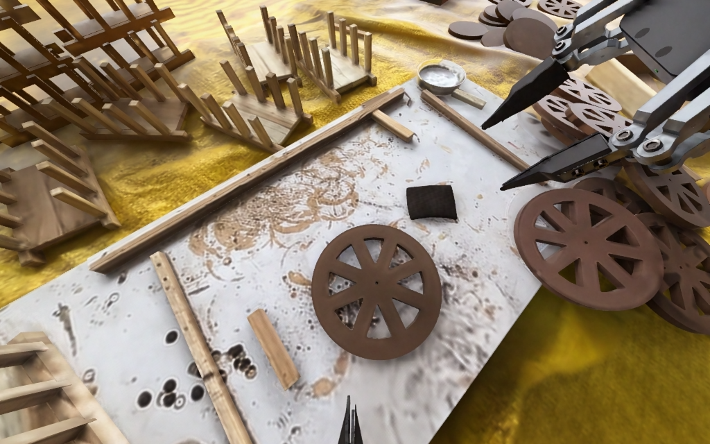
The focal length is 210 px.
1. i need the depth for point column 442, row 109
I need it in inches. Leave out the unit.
12.7
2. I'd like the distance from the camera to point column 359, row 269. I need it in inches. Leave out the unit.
8.3
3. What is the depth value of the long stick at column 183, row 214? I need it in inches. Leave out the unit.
9.0
